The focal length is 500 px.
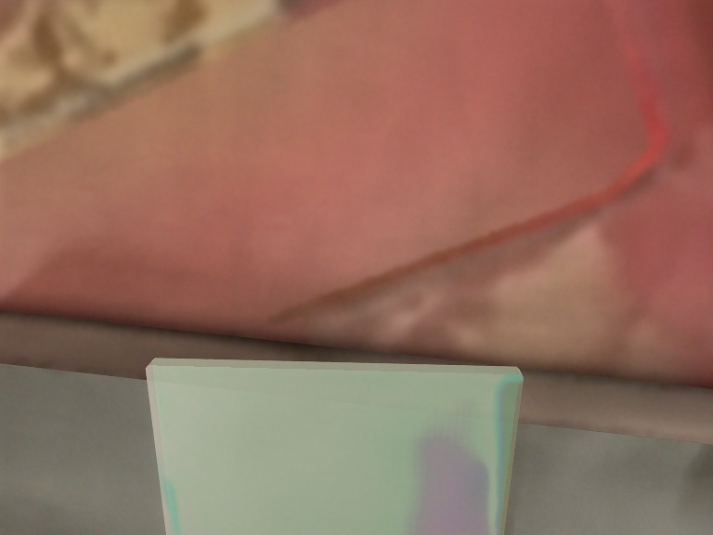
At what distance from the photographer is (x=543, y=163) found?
0.350 ft

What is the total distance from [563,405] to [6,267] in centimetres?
13.4

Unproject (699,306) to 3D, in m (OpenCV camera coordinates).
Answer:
(0.078, 0.009, 0.115)

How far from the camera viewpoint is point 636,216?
4.29 inches

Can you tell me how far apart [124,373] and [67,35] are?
7.1 cm

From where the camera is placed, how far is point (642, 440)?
0.10 metres

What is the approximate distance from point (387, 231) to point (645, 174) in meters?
0.06

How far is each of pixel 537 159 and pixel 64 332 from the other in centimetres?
11.4

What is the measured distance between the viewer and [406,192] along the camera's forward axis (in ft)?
0.36

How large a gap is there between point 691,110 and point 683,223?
24 millimetres

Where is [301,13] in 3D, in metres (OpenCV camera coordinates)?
(-0.011, -0.051, 0.100)

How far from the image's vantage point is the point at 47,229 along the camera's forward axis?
0.12 m

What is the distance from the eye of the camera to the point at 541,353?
0.396 ft

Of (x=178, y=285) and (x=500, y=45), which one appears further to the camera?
(x=178, y=285)

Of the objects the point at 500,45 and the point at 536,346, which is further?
the point at 536,346

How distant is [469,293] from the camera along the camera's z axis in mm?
117

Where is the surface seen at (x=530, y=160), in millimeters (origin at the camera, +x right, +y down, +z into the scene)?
(37, -23, 107)

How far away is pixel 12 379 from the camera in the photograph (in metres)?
0.10

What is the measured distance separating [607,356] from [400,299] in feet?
0.17

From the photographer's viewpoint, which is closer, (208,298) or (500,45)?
(500,45)

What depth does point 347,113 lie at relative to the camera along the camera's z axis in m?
0.11
